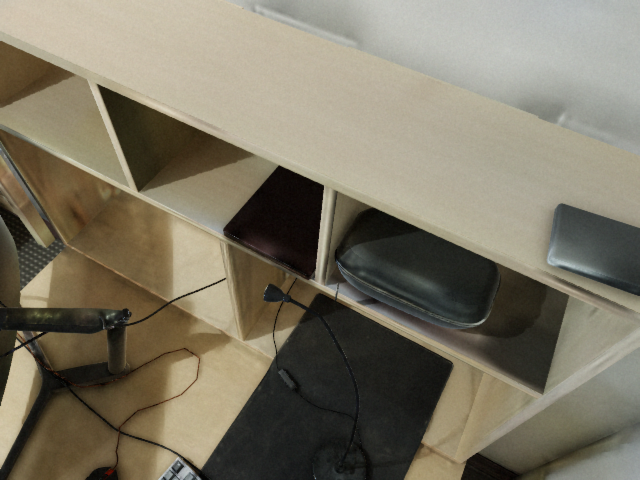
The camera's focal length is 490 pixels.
What's the camera depth reading for point (6, 187)?
[A] 3848 millimeters
[B] 998 millimeters
[C] 1960 millimeters
[C]
Camera distance of the black desk lamp @ (328, 458)?
[A] 1940 millimeters
[B] 1102 millimeters
[B]
Please report the distance between the lens and point (219, 250).
[A] 2764 millimeters
[B] 719 millimeters
[C] 5419 millimeters
[D] 1410 millimeters
[D]
camera to point (111, 330) distance pls
[A] 1520 millimeters
[B] 693 millimeters
[C] 1026 millimeters
[D] 2251 millimeters
[C]
distance from camera to point (101, 139)?
[A] 1906 millimeters
[B] 3681 millimeters
[C] 987 millimeters
[C]
